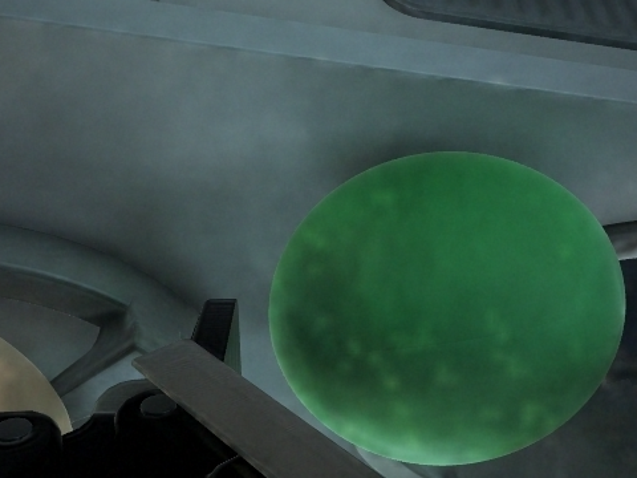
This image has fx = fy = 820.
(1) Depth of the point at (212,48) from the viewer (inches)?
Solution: Roughly 6.2 inches from the viewpoint.
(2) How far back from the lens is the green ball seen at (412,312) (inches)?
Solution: About 5.5 inches from the camera.
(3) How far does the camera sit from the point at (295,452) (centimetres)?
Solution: Approximately 8.9 centimetres.
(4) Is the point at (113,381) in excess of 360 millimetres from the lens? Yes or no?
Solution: No.
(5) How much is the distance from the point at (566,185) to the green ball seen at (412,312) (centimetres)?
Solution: 6.7 centimetres
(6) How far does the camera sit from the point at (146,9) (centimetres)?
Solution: I'd estimate 16.1 centimetres.
